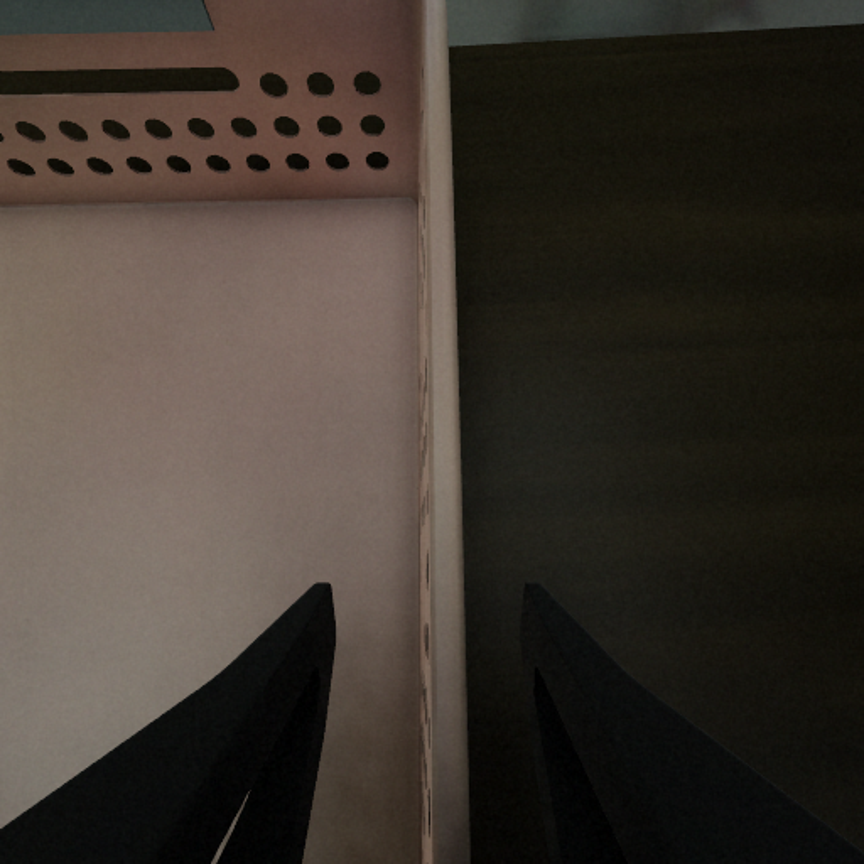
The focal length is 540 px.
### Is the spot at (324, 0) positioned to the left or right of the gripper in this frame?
left

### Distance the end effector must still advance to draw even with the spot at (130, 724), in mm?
31 mm

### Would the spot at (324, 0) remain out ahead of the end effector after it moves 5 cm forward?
yes

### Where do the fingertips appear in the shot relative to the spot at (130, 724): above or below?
above

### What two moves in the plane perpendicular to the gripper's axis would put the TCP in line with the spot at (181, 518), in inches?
left 3.4 in / down 1.3 in

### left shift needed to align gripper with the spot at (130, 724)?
yes

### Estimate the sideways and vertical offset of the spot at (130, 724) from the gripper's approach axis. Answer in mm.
left 93 mm / down 79 mm

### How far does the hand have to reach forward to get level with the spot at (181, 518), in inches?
2.9 in

